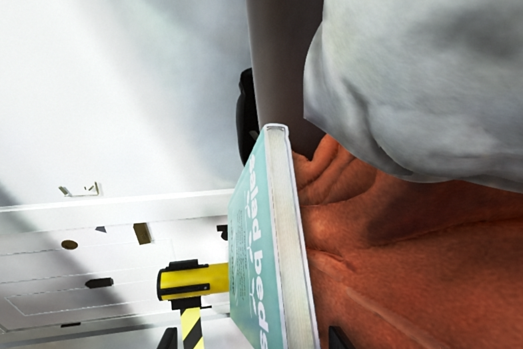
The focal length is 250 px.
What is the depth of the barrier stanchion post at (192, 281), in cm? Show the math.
Actual size: about 11.1 cm
Opposite edges: (190, 259), (195, 307)
Apparent size = sqrt((195 - 190)^2 + (307 - 259)^2) = 48 px
Depth = focal length * actual size / apparent size = 250 * 11.1 / 48 = 57.8 cm
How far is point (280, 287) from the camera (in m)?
0.145
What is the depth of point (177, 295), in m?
0.529
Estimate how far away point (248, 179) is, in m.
0.236
